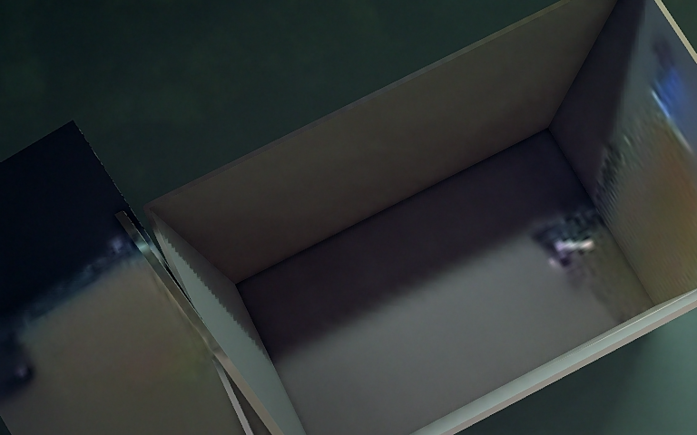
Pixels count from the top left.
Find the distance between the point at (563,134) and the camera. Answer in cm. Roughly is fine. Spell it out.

One hundred sixteen centimetres.

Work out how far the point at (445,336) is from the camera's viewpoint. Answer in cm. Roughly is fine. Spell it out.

One hundred fourteen centimetres.

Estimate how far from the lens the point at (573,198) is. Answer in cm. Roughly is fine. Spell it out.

One hundred eighteen centimetres.

